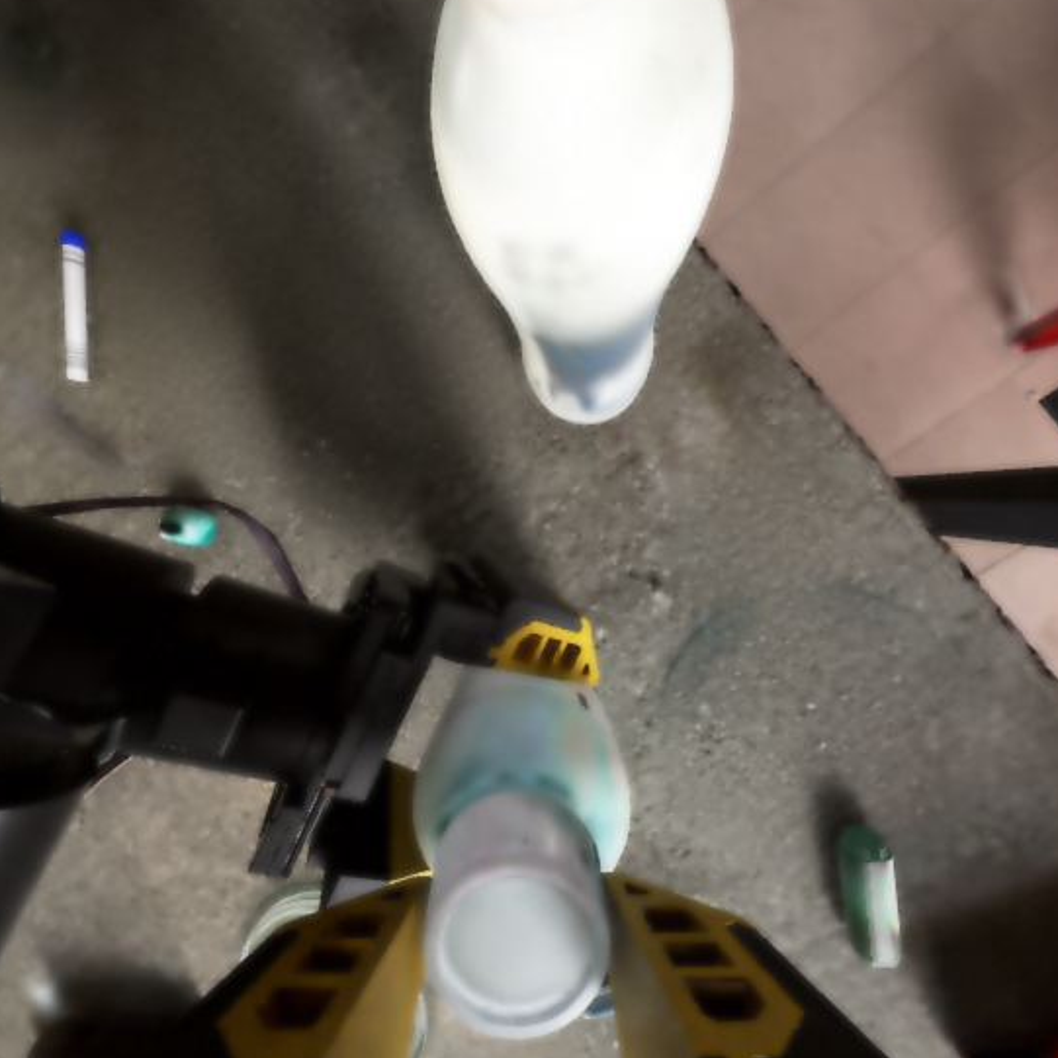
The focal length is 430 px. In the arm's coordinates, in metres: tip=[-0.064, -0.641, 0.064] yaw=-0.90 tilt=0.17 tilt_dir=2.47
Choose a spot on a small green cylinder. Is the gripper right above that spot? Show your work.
Small green cylinder: pixel (875, 925)
Going straight down, the gripper lands at: (523, 870)
Gap right in the image ≈ 0.175 m
Gap up in the image ≈ -0.129 m
Image right, in the arm's axes = (cos(yaw), sin(yaw)) = (cos(-0.90), sin(-0.90)) = (0.622, -0.783)
Image up, in the arm's axes = (-sin(yaw), cos(yaw)) = (0.783, 0.622)
Move = gap right × image right + gap up × image up = 0.175 × (0.622, -0.783) + (-0.129) × (0.783, 0.622) = (0.008, -0.217) m
New position = tip + move = (-0.064, -0.641) + (0.008, -0.217) = (-0.056, -0.858) m
Distance to move = √(0.008² + (-0.217)²) = 0.217 m
Lined up (within 0.02 m)? 0.217 ≥ 0.02, so no
